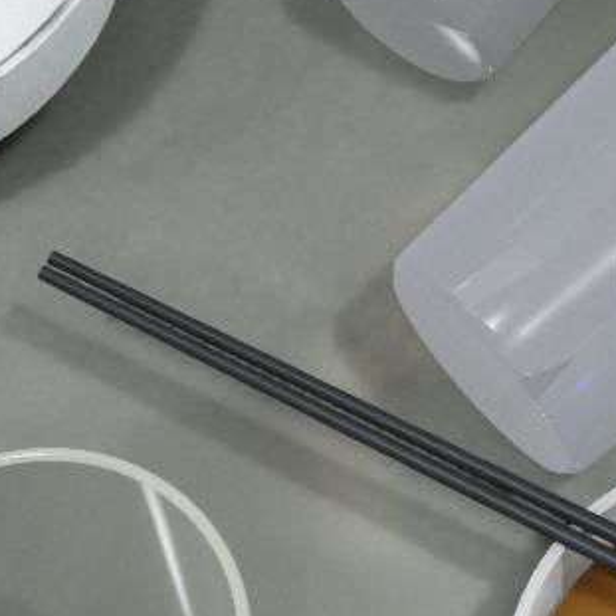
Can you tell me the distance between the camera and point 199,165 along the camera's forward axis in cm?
70.1

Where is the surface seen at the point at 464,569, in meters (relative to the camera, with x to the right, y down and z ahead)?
(0.037, 0.062, 0.645)

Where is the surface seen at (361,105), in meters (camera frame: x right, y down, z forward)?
(0.014, -0.052, 0.704)

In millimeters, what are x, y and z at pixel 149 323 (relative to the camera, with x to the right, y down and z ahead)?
(-37, 4, 634)

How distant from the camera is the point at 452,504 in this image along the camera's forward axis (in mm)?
653

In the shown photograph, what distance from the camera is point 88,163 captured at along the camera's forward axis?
0.70 meters

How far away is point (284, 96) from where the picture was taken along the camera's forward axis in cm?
70.8

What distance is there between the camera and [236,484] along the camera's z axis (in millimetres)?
661

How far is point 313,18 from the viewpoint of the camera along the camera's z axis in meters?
0.72

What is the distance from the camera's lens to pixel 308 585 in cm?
64.8

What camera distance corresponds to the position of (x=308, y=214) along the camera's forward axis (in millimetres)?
691

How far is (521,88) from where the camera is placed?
0.70m
